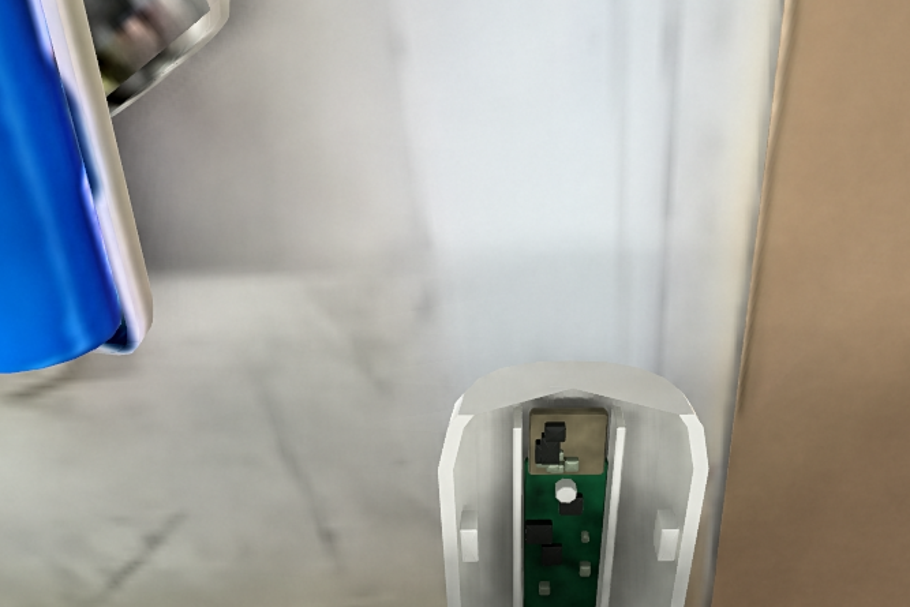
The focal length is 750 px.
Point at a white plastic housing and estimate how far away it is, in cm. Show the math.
Pixel: (609, 459)
Endpoints: (447, 598), (684, 598)
Size in the image = 684 − 447 = 237 px
Actual size ≈ 2.8 cm
Depth = focal length × actual size / size in the image = 750 × 2.8 / 237 = 8.9 cm
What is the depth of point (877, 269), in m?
0.12
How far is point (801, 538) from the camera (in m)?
0.15
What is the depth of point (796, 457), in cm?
14.1
